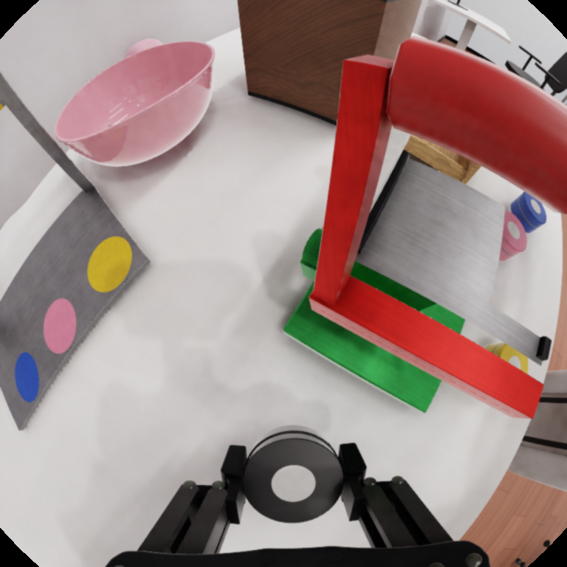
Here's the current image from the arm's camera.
1. Tell me which of the pink bowl located at (146, 122) and the rack located at (47, 308) sits nearer to the lens.
Between the pink bowl located at (146, 122) and the rack located at (47, 308), the one closer to the camera is the pink bowl.
2. Tell me which of pixel (427, 180) and pixel (201, 108) sits nearer to the lens.
Between pixel (427, 180) and pixel (201, 108), the one closer to the camera is pixel (427, 180).
3. Tell me which of pixel (238, 252) and pixel (179, 12) sits nearer to the lens.
Between pixel (238, 252) and pixel (179, 12), the one closer to the camera is pixel (238, 252).
4. Tell me which of pixel (438, 168) and pixel (430, 439) sits nearer to the lens.
Between pixel (438, 168) and pixel (430, 439), the one closer to the camera is pixel (430, 439).
5. how far is it pixel (238, 252) to the pink bowl located at (146, 122)
Give it in centimeters.
Pixel (238, 252) and the pink bowl located at (146, 122) sit about 11.1 centimeters from each other.
6. Let me know the depth of pixel (548, 285). Give it in centimeters.
The estimated depth of pixel (548, 285) from the camera is 16.3 centimeters.
7. How much distance lies between the rack located at (47, 308) and pixel (548, 285), point to point? Give it in centimeters.
A string stretched from the rack located at (47, 308) to pixel (548, 285) would measure 46.4 centimeters.
